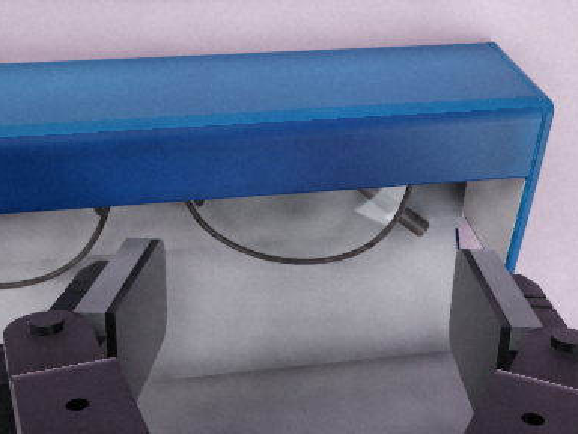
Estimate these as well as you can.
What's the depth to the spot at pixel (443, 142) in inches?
roughly 6 inches
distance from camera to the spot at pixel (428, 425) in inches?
roughly 6 inches
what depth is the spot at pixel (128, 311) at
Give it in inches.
roughly 5 inches
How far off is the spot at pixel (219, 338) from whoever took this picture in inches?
roughly 8 inches
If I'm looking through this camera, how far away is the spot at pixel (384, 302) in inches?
roughly 8 inches
